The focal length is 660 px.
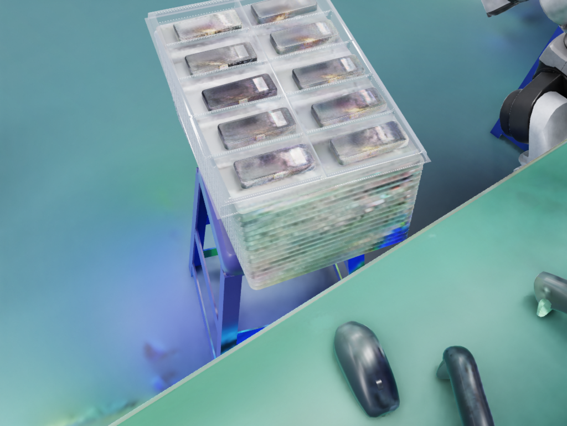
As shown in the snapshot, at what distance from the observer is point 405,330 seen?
2.642 feet

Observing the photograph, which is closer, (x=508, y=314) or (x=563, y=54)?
(x=508, y=314)

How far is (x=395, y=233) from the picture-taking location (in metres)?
1.154

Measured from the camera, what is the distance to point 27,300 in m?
1.643

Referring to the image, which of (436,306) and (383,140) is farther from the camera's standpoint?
(383,140)

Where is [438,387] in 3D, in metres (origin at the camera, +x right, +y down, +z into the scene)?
(0.180, 0.202, 0.763)

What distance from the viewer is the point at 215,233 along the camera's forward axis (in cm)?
121.3

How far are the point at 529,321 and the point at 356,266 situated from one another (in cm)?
48.7

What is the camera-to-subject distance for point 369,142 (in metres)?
0.981

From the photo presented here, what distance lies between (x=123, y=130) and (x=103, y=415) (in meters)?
0.871

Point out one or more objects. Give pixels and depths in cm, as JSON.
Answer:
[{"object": "blue stool", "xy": [231, 313], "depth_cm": 127.4}, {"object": "black barcode scanner", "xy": [460, 370], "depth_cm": 71.3}, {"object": "black mouse", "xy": [359, 374], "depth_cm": 74.0}]

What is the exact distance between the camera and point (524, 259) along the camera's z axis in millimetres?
869

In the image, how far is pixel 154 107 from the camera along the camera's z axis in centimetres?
204.6

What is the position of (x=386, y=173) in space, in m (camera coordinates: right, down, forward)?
(0.153, -0.058, 0.976)

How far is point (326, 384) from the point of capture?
762 mm

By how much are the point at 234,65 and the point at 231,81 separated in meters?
0.030

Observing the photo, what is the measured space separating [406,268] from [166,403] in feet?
1.130

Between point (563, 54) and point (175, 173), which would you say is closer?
point (563, 54)
